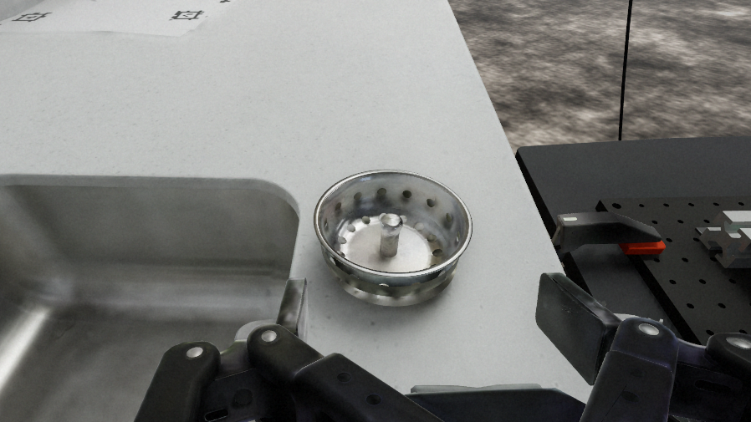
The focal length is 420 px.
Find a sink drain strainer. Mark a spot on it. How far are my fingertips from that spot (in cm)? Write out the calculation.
Where the fingertips would meet: pixel (416, 281), depth ≈ 16.9 cm
Sink drain strainer: pixel (359, 238), depth ≈ 24.5 cm
Forward = object depth − fingertip depth = 24.5 − 16.9 = 7.6 cm
Right of the fingertips ≈ -1.8 cm
Down from the fingertips ≈ -1.4 cm
Total distance = √(forward² + right² + down²) = √(7.6² + (-1.8)² + (-1.4)²) = 7.9 cm
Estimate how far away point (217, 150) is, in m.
0.33
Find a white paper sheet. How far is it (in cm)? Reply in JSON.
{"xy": [167, 5], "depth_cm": 60.2}
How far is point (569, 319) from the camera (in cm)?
13.3
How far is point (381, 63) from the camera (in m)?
0.43
